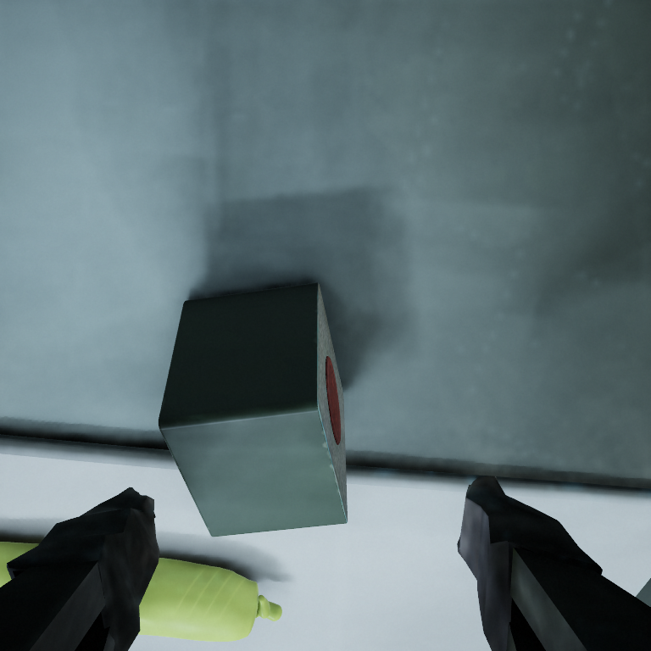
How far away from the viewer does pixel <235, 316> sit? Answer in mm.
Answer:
155 millimeters
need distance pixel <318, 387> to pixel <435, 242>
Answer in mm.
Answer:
41 millimeters
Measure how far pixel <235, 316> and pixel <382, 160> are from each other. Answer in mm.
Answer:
43 millimeters
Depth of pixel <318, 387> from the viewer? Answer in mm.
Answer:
136 millimeters
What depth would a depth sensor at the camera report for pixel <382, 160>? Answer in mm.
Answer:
142 millimeters
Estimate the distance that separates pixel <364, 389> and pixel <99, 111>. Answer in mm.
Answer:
87 millimeters
